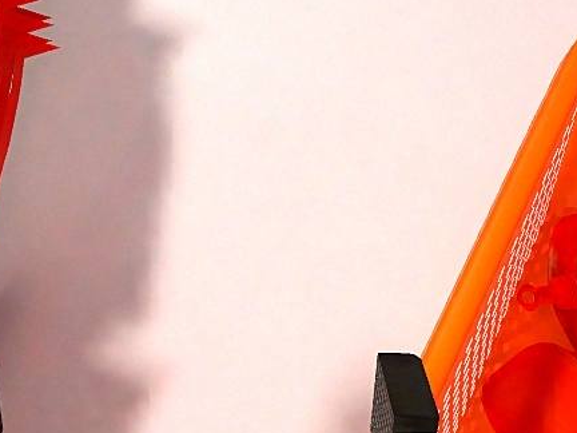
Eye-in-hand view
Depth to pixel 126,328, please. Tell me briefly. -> 0.313m or so.
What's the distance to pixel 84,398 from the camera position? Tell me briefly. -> 0.305m from the camera.
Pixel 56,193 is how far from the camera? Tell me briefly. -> Estimated at 0.327m.
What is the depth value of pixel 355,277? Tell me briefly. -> Roughly 0.325m.
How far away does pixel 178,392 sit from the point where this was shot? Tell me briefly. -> It's roughly 0.308m from the lens.
